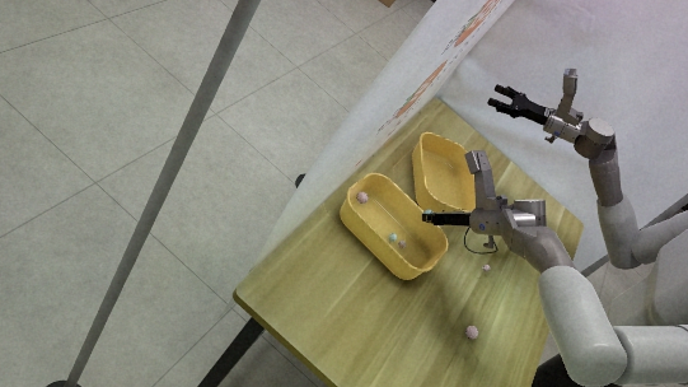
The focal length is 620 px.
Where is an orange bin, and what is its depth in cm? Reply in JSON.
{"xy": [385, 204], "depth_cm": 146.5}
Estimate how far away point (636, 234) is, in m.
1.54
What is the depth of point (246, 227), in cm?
217.7
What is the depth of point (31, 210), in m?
1.82
